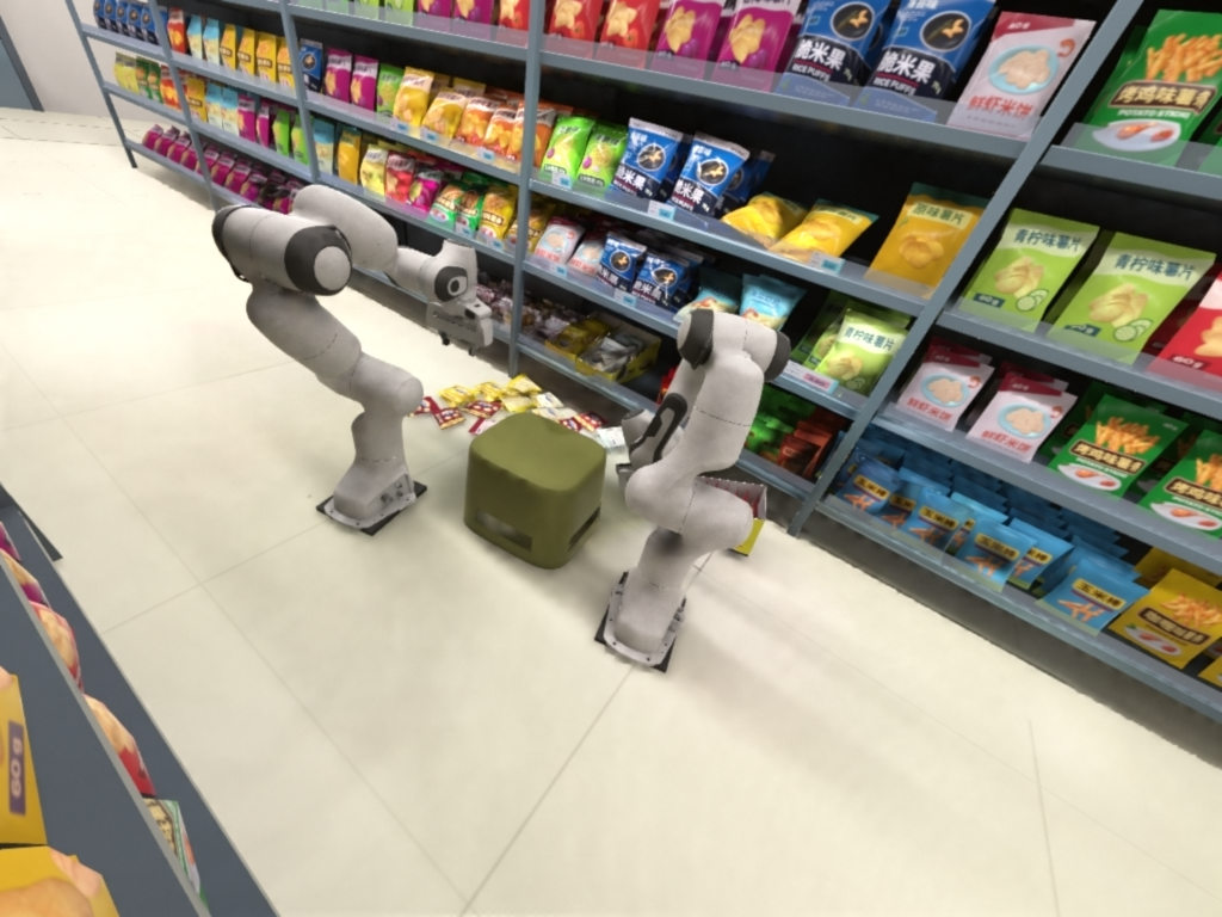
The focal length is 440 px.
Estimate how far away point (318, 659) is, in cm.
84.8
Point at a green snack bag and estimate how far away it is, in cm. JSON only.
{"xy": [572, 135], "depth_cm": 130.8}
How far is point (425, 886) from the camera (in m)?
0.638
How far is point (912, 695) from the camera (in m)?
1.032
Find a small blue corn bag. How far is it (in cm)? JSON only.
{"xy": [1100, 591], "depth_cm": 103.9}
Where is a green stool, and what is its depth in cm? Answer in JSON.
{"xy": [549, 500], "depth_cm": 99.2}
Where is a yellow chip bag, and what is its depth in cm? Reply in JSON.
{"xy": [417, 84], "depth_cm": 156.1}
